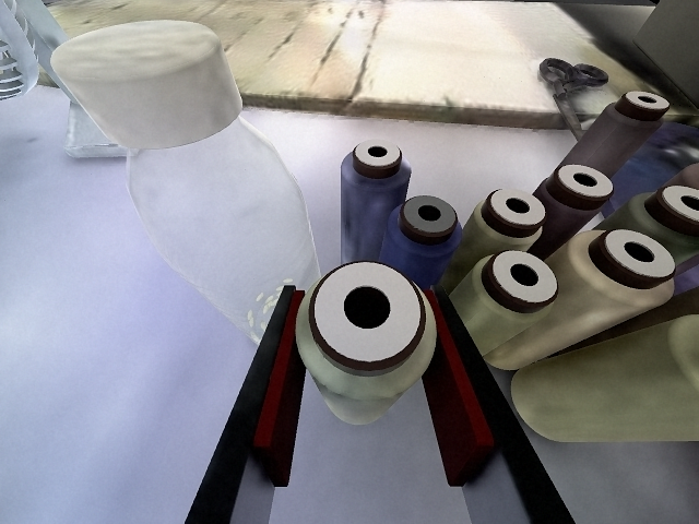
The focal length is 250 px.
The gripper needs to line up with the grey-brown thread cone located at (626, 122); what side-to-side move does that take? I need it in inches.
right 7.0
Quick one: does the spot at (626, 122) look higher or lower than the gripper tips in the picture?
higher
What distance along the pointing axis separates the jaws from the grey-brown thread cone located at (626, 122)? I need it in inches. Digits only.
5.2
